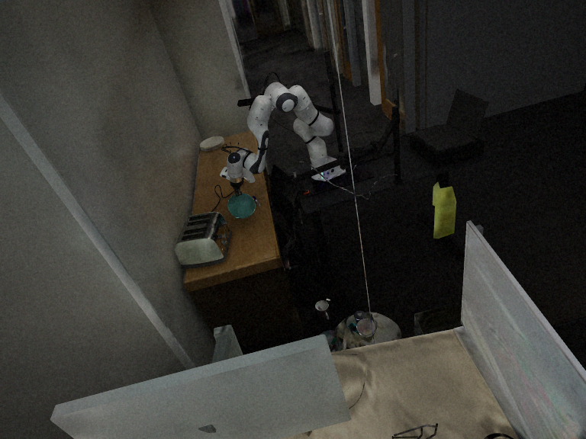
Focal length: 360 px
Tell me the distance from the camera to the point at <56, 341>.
around 1.51 m

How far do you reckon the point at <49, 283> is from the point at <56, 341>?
around 0.34 m

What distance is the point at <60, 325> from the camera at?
around 1.46 m

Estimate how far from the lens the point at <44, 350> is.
around 1.53 m

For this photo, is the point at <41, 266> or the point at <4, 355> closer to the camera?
the point at <41, 266>

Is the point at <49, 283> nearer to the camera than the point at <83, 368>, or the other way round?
the point at <49, 283>

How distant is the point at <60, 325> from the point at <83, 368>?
around 0.30 m

